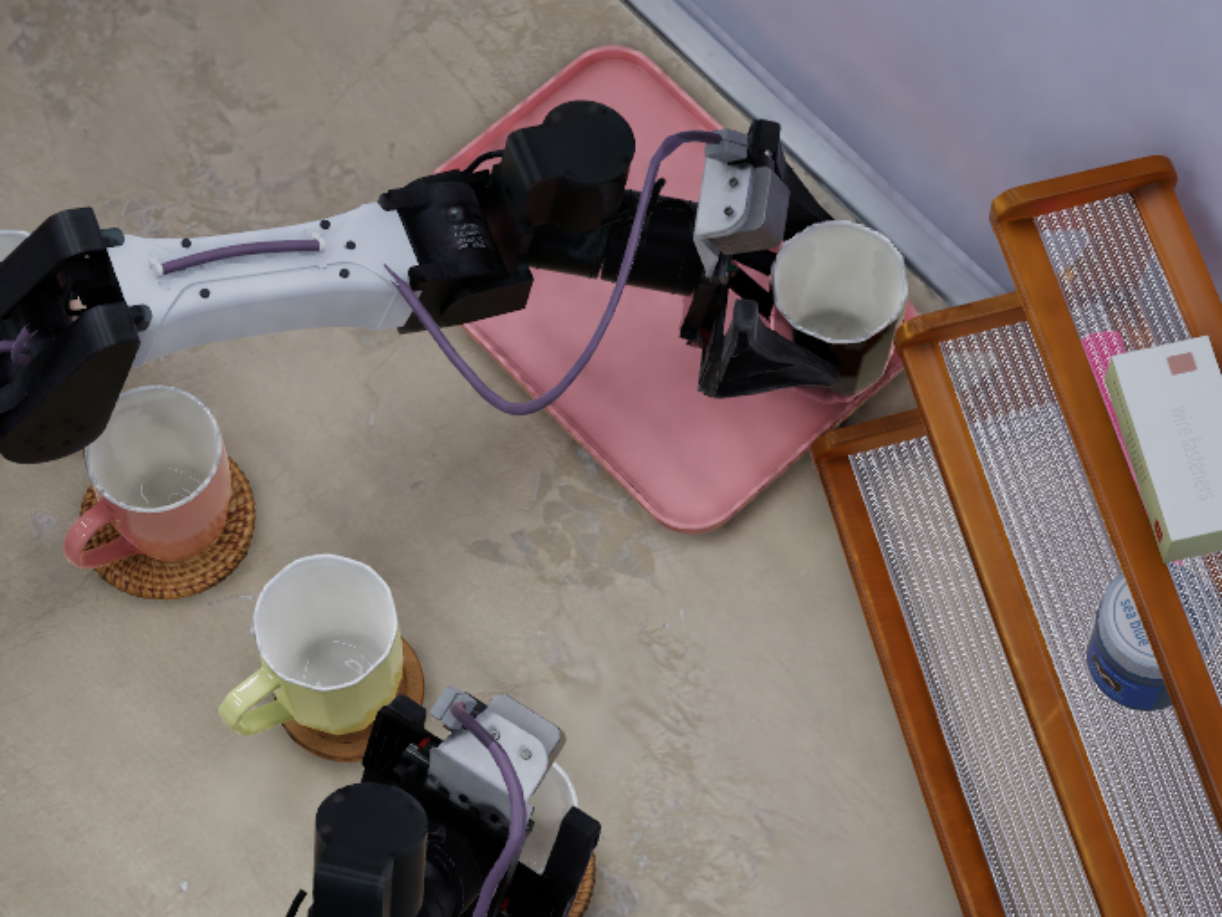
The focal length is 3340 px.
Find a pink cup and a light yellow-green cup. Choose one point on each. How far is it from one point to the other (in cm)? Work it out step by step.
Pink cup: at (138, 455), depth ~ 205.3 cm
Light yellow-green cup: at (307, 656), depth ~ 202.5 cm
Offset in the image plane ~ 16.2 cm
Depth offset = 205.3 - 202.5 = 2.8 cm
Total distance = sqrt(offset in the image plane**2 + depth offset**2) = sqrt(16.2**2 + 2.8**2) = 16.4 cm
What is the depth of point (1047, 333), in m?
1.814
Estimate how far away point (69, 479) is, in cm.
209.0
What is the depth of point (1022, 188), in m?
1.832
